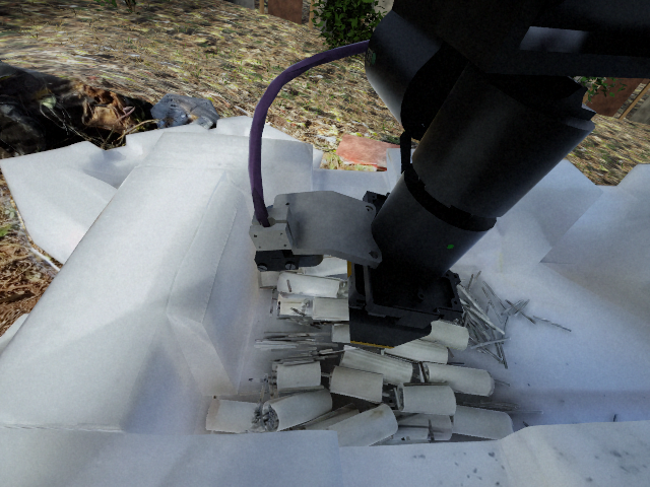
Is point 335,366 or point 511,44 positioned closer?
point 511,44

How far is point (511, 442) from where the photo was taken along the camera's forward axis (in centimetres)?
14.2

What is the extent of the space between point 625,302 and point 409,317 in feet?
1.182

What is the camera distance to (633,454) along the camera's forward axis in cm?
12.7

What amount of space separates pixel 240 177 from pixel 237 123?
0.876 m

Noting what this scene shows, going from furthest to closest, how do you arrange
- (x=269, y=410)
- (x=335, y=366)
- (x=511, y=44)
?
(x=335, y=366), (x=269, y=410), (x=511, y=44)

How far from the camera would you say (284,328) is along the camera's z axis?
284mm

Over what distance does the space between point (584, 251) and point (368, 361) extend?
1.075 feet

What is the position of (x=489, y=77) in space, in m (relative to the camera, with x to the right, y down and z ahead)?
(0.064, -0.065, 0.118)

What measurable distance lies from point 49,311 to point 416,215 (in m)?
0.187

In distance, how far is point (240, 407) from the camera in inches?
8.75

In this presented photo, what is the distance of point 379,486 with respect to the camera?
13.4cm

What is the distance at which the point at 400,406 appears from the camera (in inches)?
9.32

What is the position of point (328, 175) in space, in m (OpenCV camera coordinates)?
(0.004, -0.070, 0.306)

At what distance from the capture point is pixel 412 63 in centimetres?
15.1

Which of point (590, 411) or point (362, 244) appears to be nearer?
point (362, 244)

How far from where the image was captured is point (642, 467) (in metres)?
0.124
